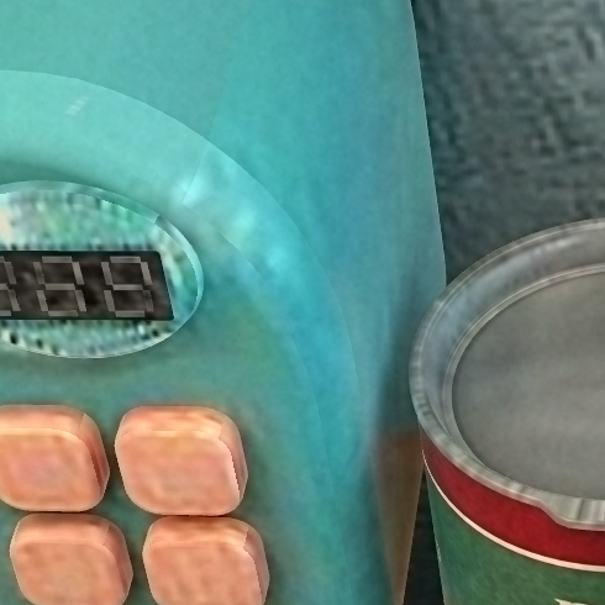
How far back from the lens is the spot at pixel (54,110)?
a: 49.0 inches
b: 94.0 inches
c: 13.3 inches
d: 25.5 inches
c

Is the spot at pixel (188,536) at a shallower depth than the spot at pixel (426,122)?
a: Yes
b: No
a

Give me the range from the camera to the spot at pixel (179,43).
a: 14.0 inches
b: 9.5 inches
a

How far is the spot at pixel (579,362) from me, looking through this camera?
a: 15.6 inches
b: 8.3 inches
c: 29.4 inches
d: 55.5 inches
a

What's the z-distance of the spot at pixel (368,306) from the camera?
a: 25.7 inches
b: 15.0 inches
b

